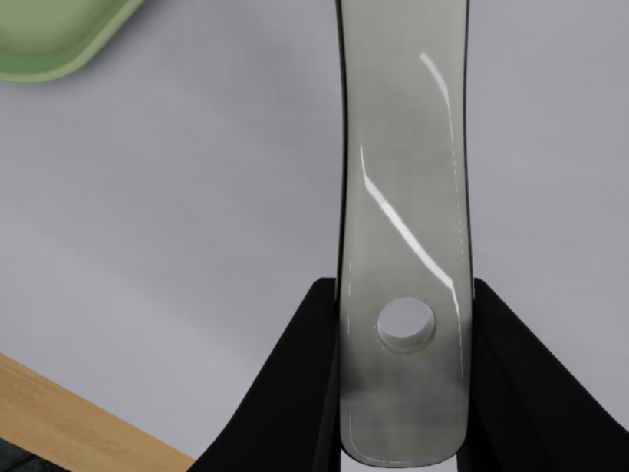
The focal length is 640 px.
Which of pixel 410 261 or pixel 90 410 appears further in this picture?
pixel 90 410

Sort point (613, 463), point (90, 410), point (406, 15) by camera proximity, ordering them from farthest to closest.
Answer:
point (90, 410) → point (406, 15) → point (613, 463)

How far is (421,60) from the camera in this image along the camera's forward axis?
0.217 ft

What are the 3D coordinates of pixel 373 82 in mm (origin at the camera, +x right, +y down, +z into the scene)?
(6, -16, 66)

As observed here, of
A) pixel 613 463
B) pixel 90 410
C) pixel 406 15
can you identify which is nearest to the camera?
pixel 613 463

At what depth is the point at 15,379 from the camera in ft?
1.194

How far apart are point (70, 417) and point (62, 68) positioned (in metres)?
0.246

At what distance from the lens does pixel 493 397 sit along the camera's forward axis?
6.1 cm

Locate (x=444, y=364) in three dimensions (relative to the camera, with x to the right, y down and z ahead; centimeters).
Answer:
(1.4, 1.4, 7.0)

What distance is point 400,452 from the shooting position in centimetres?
7.4

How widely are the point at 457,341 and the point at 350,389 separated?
13 mm

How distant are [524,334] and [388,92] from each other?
29mm

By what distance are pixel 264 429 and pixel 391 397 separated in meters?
0.024

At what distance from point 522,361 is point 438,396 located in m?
0.014

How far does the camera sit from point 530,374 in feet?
0.188

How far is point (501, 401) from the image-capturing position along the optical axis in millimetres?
59

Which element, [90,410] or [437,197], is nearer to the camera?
[437,197]

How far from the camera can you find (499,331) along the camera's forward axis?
0.065m

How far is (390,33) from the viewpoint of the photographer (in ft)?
0.217

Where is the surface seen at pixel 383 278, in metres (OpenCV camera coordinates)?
(0.007, 0.005, 0.068)

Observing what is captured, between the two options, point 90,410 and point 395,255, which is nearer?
point 395,255

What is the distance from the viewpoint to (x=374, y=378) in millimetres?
71
